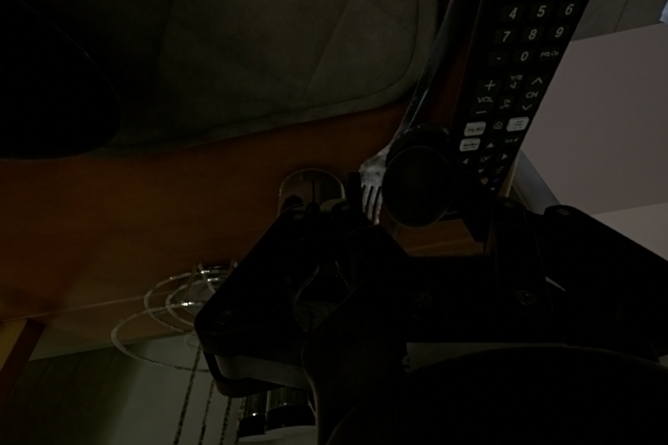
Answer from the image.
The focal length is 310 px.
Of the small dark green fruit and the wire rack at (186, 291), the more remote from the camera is the wire rack.
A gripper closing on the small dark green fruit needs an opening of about 39 mm.
